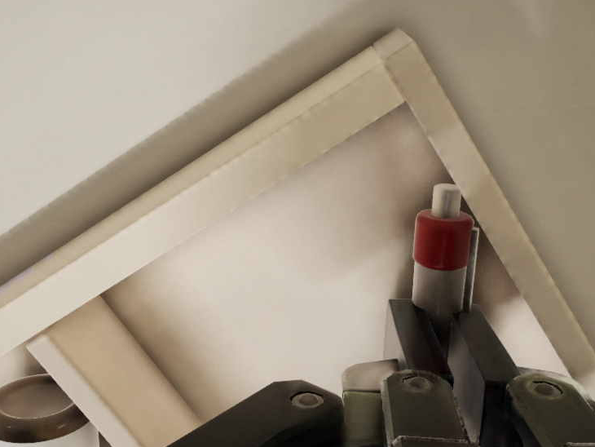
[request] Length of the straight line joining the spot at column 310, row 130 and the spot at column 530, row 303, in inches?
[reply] about 2.1 inches
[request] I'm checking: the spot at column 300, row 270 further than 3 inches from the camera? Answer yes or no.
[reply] yes
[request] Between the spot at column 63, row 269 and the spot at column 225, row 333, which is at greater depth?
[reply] the spot at column 225, row 333
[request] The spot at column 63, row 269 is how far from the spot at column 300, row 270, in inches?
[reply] about 2.1 inches
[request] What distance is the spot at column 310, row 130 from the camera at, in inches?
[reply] about 5.3 inches
